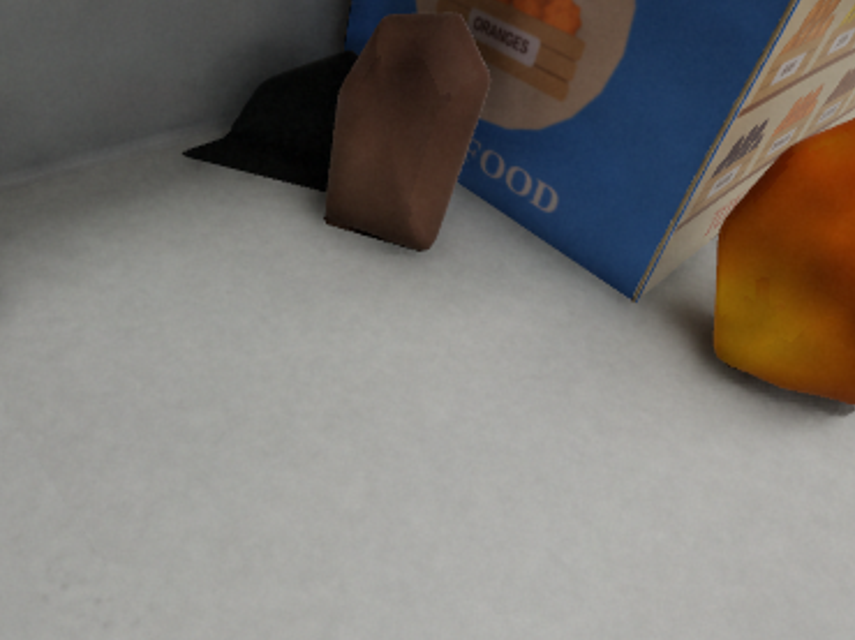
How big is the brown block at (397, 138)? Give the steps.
Physical size ≈ 9.7 cm
Opposite edges: (365, 235), (439, 14)
Size in the image = sqrt((439 - 365)^2 + (235 - 14)^2) = 233 px
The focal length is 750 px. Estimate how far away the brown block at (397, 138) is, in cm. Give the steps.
Depth = focal length * physical size / size in the image = 750 * 9.7 / 233 = 31.2 cm
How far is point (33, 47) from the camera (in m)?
0.297
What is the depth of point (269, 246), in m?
0.316
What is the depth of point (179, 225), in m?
0.318
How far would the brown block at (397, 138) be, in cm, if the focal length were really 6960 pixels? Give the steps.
Depth = focal length * physical size / size in the image = 6960 * 9.7 / 233 = 289.8 cm
